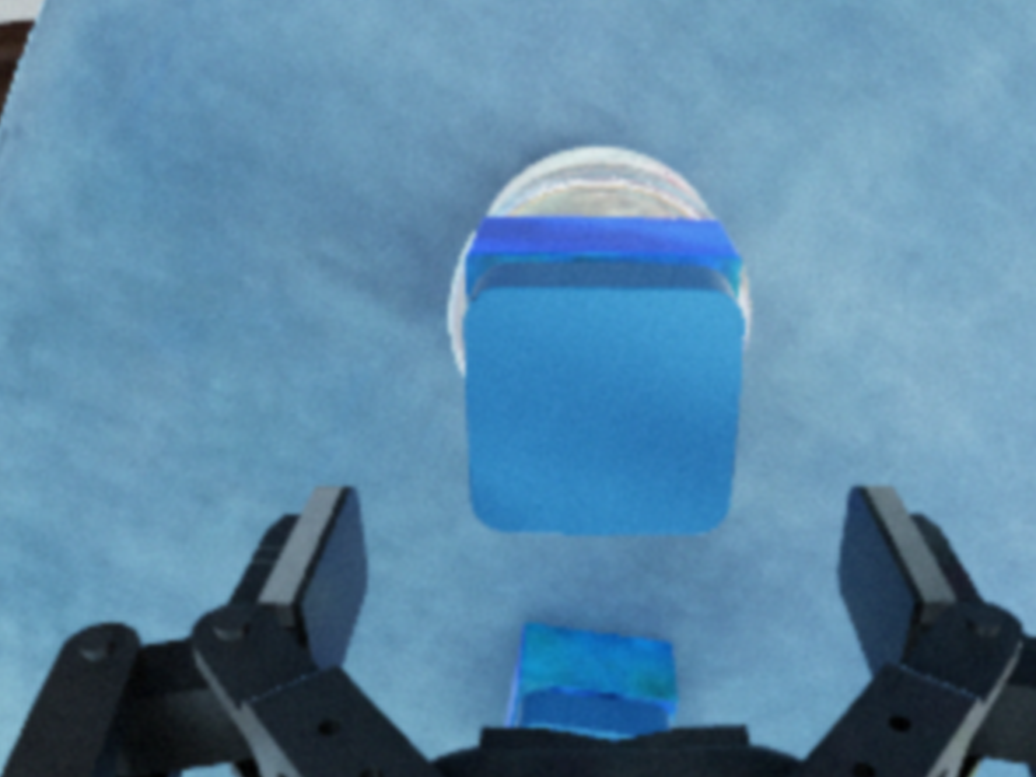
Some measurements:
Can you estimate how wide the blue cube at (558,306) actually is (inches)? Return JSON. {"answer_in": 2.3}
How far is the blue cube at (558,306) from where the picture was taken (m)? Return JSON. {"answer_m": 0.192}
